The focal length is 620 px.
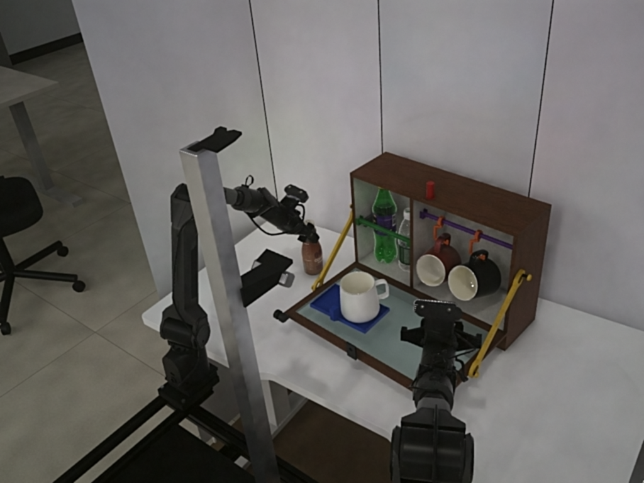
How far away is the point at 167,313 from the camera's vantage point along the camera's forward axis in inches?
52.30

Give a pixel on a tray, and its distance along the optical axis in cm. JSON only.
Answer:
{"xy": [332, 304], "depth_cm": 154.6}

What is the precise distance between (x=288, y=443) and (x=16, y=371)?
1220mm

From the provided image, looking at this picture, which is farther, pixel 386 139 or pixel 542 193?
pixel 386 139

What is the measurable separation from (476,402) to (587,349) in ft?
1.026

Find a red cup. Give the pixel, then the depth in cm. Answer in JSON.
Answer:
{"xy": [434, 270], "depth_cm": 156.3}

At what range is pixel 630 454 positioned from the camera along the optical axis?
1202mm

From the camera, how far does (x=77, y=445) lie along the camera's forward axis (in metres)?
2.206

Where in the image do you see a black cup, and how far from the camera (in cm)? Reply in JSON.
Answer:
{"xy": [477, 272], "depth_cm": 140.6}

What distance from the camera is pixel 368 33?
59.72 inches

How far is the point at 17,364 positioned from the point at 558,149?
89.35 inches

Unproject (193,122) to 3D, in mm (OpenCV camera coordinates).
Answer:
(-343, -318, 1657)

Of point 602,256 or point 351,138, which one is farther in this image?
point 351,138

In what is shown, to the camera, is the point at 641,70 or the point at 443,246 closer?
the point at 641,70

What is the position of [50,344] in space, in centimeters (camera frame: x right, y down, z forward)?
(-116.4, 44.4, 266.4)

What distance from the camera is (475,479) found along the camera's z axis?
1.185m

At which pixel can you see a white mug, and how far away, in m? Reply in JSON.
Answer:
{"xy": [365, 307], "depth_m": 1.452}

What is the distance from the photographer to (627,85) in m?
1.226

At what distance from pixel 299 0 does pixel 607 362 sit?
114.5 cm

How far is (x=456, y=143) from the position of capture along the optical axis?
152.4 centimetres

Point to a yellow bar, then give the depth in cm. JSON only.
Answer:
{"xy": [341, 238], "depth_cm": 161.6}

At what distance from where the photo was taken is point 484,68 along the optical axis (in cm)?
138.6
